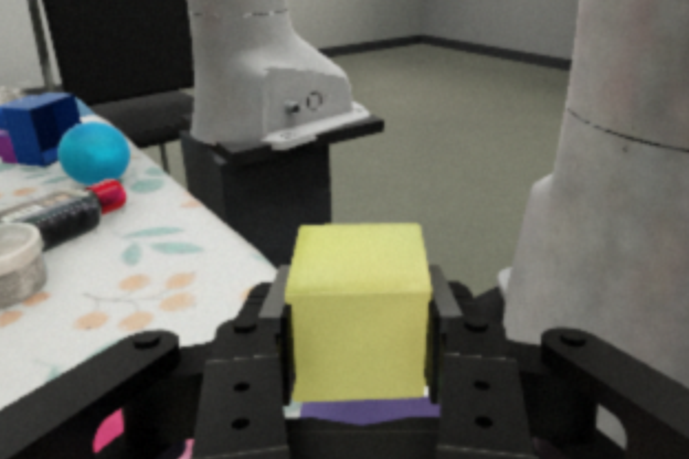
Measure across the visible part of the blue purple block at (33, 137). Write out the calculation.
Real size ≈ 7.6 cm
Endpoints: (33, 95), (33, 165)
Size in the image = 165 - 95 = 70 px
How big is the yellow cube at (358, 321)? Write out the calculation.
Real size ≈ 4.6 cm
Endpoints: (356, 225), (361, 398)
Size in the image = √((361 - 356)² + (398 - 225)²) = 173 px
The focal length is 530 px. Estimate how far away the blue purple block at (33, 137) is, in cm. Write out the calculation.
Depth = focal length × real size / size in the image = 530 × 7.6 / 70 = 57.5 cm
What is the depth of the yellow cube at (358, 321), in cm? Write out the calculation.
Depth = focal length × real size / size in the image = 530 × 4.6 / 173 = 14.1 cm
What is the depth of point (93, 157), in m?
0.491
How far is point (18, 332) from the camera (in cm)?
32.9
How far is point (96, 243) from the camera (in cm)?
42.6
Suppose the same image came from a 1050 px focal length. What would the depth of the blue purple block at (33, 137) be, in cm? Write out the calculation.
Depth = focal length × real size / size in the image = 1050 × 7.6 / 70 = 114.0 cm
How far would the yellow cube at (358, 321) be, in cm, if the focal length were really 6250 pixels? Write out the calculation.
Depth = focal length × real size / size in the image = 6250 × 4.6 / 173 = 166.2 cm
